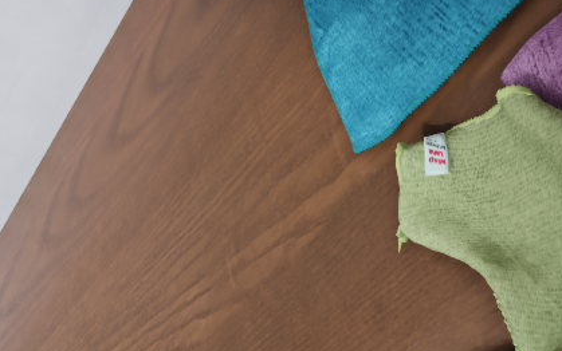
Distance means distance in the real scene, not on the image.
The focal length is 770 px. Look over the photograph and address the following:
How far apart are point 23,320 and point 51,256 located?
0.11 meters

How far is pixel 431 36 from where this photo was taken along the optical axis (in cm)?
40.9

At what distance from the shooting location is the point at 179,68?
660mm

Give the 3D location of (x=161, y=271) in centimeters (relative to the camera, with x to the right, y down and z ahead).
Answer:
(-9.9, 7.9, 65.3)

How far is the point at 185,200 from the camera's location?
630mm

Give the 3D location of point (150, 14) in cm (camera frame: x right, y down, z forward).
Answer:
(-12.1, -15.1, 71.7)

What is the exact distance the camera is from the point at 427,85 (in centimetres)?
41.0

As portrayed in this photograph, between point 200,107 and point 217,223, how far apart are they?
9.9 cm

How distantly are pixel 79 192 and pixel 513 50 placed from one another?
55.9cm

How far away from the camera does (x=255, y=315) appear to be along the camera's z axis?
1.754 ft

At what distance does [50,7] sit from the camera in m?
0.74

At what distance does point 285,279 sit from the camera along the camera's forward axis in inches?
20.09

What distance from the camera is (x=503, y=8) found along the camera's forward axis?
14.66 inches

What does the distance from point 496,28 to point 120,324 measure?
463 mm

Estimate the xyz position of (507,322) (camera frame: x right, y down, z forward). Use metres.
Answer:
(0.100, 0.065, 0.345)

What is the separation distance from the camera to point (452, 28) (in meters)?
0.40
